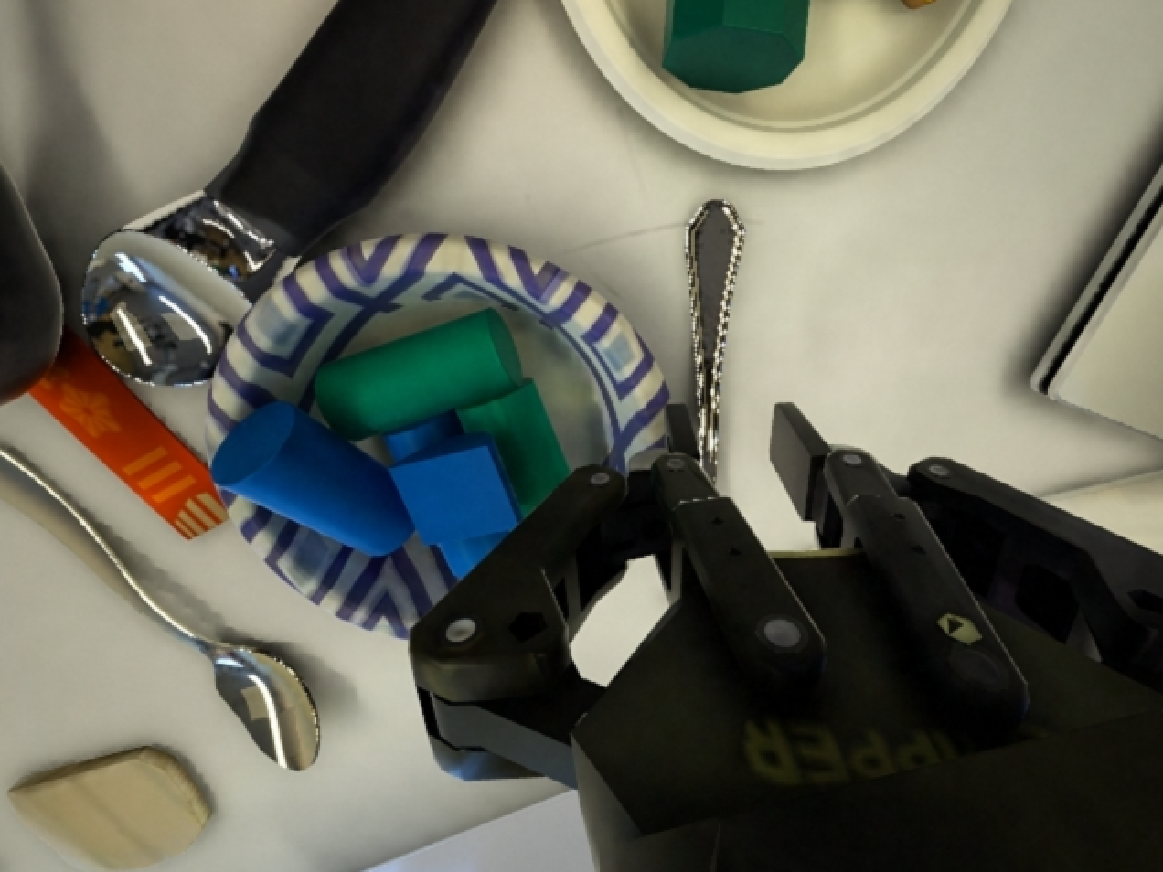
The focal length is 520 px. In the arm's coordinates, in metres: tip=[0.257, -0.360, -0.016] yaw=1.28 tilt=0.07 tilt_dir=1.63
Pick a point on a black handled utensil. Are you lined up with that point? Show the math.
Black handled utensil: at (414, 15)
Going straight down, the gripper lands at: (704, 392)
Offset right in the picture ≈ -0.088 m
Offset up in the picture ≈ 0.120 m
Picture right, in the arm's axes = (cos(yaw), sin(yaw)) = (cos(1.28), sin(1.28)) = (0.287, 0.958)
Picture up, in the arm's axes = (-sin(yaw), cos(yaw)) = (-0.958, 0.287)
Move = offset right · picture right + offset up · picture up = -0.088 · (0.287, 0.958) + 0.120 · (-0.958, 0.287) = (-0.140, -0.050) m
New position = tip + move = (0.257, -0.360) + (-0.140, -0.050) = (0.117, -0.410) m
Length of the move = √((-0.140)² + (-0.050)²) = 0.149 m
Lined up (within 0.02 m)? 0.149 ≥ 0.02, so no
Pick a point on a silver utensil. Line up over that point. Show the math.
Silver utensil: at (258, 679)
Going straight down, the gripper lands at: (704, 392)
Offset right in the picture ≈ -0.198 m
Offset up in the picture ≈ -0.130 m
Picture right, in the arm's axes = (cos(yaw), sin(yaw)) = (cos(1.28), sin(1.28)) = (0.287, 0.958)
Picture up, in the arm's axes = (-sin(yaw), cos(yaw)) = (-0.958, 0.287)
Move = offset right · picture right + offset up · picture up = -0.198 · (0.287, 0.958) + (-0.130) · (-0.958, 0.287) = (0.068, -0.227) m
New position = tip + move = (0.257, -0.360) + (0.068, -0.227) = (0.325, -0.587) m
Length of the move = √(0.068² + (-0.227)²) = 0.237 m
Lined up to begin with (within 0.02 m)? 0.237 ≥ 0.02, so no
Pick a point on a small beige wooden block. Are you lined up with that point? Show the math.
Small beige wooden block: at (127, 788)
Going straight down, the gripper lands at: (704, 392)
Offset right in the picture ≈ -0.265 m
Offset up in the picture ≈ -0.183 m
Picture right, in the arm's axes = (cos(yaw), sin(yaw)) = (cos(1.28), sin(1.28)) = (0.287, 0.958)
Picture up, in the arm's axes = (-sin(yaw), cos(yaw)) = (-0.958, 0.287)
Move = offset right · picture right + offset up · picture up = -0.265 · (0.287, 0.958) + (-0.183) · (-0.958, 0.287) = (0.099, -0.306) m
New position = tip + move = (0.257, -0.360) + (0.099, -0.306) = (0.356, -0.666) m
Length of the move = √(0.099² + (-0.306)²) = 0.322 m
Lined up (within 0.02 m)? 0.322 ≥ 0.02, so no
